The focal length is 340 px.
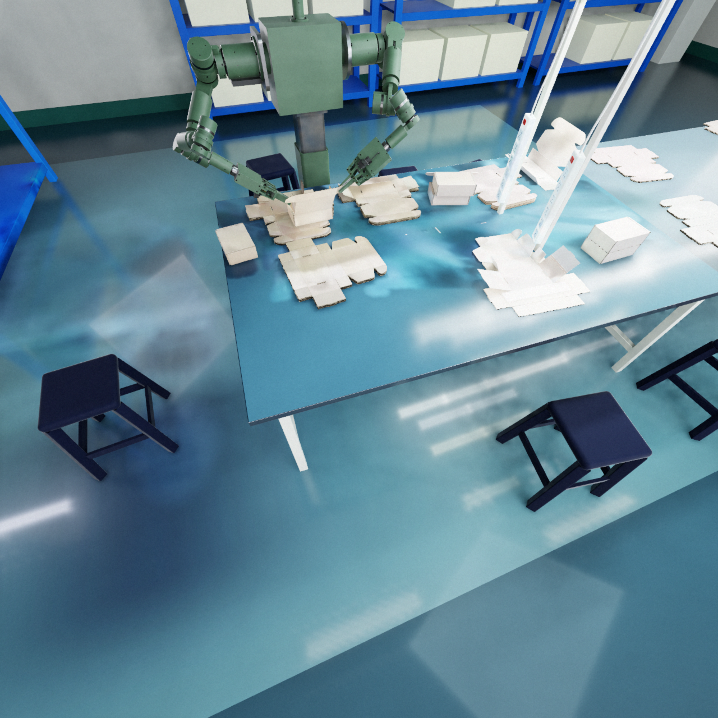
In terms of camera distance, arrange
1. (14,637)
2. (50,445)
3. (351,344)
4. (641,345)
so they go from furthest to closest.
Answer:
(641,345) > (50,445) > (14,637) > (351,344)

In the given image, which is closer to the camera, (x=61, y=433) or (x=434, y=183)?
(x=61, y=433)

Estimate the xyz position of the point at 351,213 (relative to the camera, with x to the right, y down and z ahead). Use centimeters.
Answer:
(-3.3, -67.9, 159.3)

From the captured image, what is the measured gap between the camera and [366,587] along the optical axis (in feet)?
4.534

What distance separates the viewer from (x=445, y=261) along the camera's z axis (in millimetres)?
1405

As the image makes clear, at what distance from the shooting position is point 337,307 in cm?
124.6

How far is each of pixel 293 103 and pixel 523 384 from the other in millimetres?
1817

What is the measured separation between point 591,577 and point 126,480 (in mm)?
2095

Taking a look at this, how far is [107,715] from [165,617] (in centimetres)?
28.7

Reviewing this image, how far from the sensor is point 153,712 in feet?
3.837

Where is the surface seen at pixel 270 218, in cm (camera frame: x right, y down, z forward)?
(-40.0, -63.3, 153.8)

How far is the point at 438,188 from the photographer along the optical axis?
1.555 m

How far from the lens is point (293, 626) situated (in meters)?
1.307

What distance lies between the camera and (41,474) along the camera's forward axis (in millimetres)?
1620

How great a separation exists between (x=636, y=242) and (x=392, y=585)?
5.596ft

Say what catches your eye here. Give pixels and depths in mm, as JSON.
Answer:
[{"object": "flat brown cardboard blank", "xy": [280, 211], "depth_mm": 1570}, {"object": "stool", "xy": [609, 435], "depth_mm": 1290}]

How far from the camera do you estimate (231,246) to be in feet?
4.447

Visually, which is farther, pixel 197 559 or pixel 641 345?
pixel 641 345
